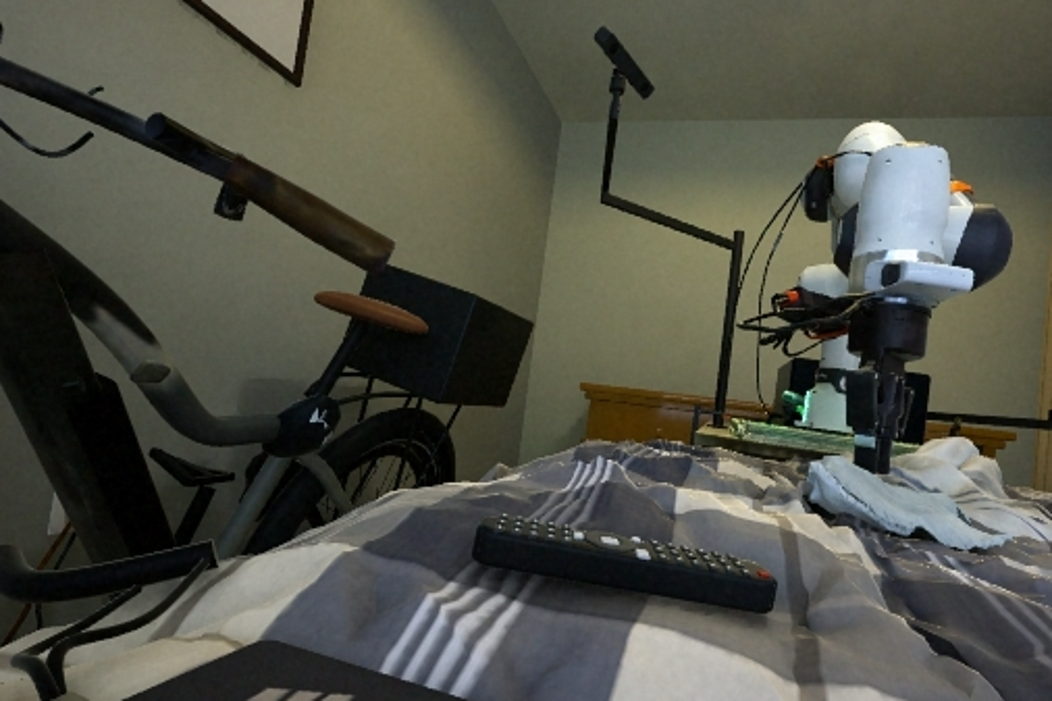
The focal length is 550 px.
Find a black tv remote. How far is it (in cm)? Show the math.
Location: (734, 583)
Edges: (474, 536), (777, 589)
Apparent span = √((777 - 474)² + (589 - 536)²) = 308 px
Actual span ≈ 16.6 cm
Distance from the camera = focal length · actual span / apparent span = 550 · 16.6 / 308 = 29.6 cm
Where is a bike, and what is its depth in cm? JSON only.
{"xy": [462, 354], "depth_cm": 125.3}
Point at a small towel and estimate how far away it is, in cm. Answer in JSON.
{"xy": [826, 479], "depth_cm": 52.8}
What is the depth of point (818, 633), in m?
0.288
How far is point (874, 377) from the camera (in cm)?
53.3
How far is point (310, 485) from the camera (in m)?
1.098
